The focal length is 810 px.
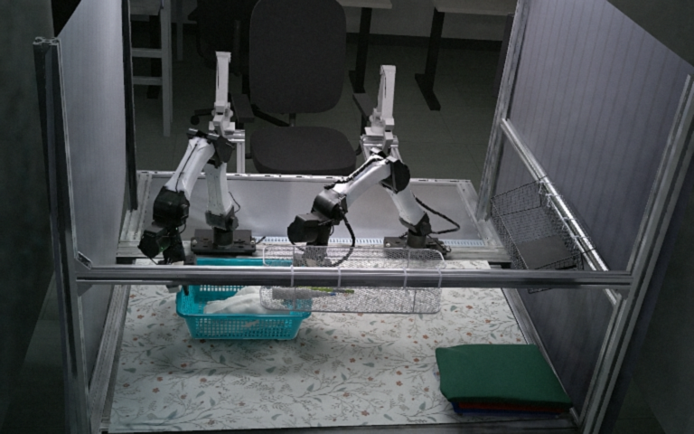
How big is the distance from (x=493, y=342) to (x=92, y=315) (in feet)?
3.54

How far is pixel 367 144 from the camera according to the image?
3274 mm

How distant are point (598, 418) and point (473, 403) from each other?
12.01 inches

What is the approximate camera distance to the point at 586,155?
208.8 centimetres

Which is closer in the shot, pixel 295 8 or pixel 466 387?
pixel 466 387

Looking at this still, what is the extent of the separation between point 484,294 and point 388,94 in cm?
95.0

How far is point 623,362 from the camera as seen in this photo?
6.274ft

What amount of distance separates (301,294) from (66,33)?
27.22 inches

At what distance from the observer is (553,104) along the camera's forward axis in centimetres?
230.2

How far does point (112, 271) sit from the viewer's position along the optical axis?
63.66 inches

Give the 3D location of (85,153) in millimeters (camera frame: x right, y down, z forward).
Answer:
(-576, -140, 1794)

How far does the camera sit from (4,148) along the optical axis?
75.36 inches

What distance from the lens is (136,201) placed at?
2685mm

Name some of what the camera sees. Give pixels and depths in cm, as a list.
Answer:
- teal plastic basket (184, 304): 216.8 cm

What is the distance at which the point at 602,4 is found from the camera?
1990 millimetres

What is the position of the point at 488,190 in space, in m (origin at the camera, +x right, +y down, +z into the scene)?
(0.487, -0.092, 2.804)

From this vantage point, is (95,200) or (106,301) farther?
(106,301)

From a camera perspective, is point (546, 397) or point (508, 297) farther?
point (508, 297)
